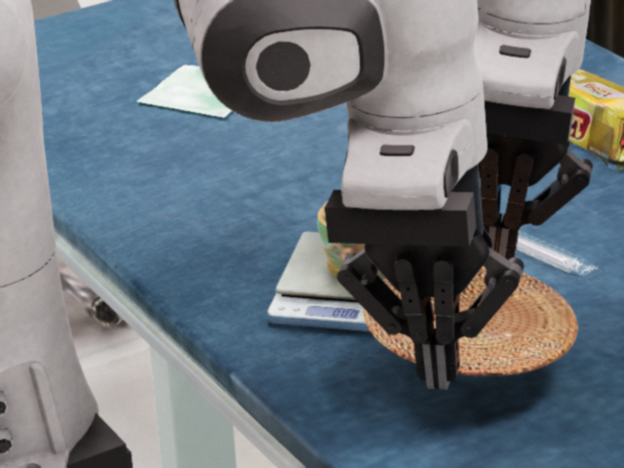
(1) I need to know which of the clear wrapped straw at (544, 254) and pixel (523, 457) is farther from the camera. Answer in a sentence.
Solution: That's the clear wrapped straw at (544, 254).
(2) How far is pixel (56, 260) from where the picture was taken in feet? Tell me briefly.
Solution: Roughly 4.5 ft from the viewpoint.
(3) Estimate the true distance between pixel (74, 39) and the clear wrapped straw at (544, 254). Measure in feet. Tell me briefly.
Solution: approx 2.2 ft
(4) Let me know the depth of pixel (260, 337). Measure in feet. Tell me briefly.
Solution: 5.0 ft, roughly.
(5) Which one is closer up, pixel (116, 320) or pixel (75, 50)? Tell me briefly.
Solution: Closer: pixel (75, 50)
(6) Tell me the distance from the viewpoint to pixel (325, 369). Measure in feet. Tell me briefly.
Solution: Estimated at 4.9 ft.
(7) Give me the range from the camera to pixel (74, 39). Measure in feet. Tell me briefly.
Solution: About 6.8 ft from the camera.
